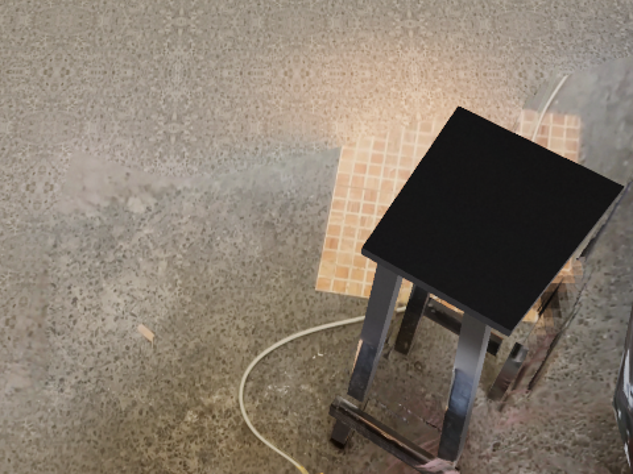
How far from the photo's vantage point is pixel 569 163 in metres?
1.586

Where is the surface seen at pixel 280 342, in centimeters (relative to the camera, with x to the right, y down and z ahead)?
(-8.5, 25.0, 235.7)

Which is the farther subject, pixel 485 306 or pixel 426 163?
pixel 426 163

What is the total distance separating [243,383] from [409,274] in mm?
925

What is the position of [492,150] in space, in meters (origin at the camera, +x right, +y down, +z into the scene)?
(0.281, -0.138, 1.595)

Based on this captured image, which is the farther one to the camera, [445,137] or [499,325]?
[445,137]

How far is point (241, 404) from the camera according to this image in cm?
227.6

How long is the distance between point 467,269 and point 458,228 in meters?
0.071

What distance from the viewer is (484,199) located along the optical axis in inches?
60.89

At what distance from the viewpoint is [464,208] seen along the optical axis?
60.51 inches

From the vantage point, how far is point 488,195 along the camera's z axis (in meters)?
1.551

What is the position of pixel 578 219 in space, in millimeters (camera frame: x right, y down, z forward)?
(403, -27, 1533)

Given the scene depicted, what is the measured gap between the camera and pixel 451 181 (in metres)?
1.563

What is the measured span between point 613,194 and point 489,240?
0.726 feet

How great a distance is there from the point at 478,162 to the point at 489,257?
0.173 metres

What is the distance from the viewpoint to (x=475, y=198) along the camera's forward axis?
5.077 feet

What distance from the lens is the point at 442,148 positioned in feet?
5.233

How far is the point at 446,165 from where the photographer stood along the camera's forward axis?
157.8 centimetres

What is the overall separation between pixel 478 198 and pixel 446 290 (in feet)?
0.568

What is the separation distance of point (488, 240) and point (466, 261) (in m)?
0.052
